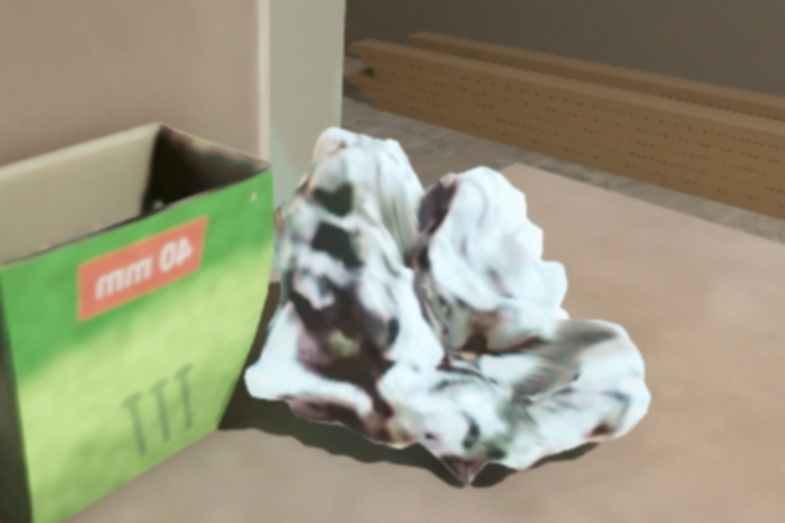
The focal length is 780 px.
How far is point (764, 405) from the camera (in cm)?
23.2
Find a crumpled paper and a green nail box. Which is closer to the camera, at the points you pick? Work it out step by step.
Crumpled paper: at (435, 351), depth ≈ 20.8 cm
Green nail box: at (86, 267), depth ≈ 16.7 cm
Comparison: 16.7 < 20.8
Closer to the camera: green nail box
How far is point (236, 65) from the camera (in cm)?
25.9
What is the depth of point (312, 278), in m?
0.20
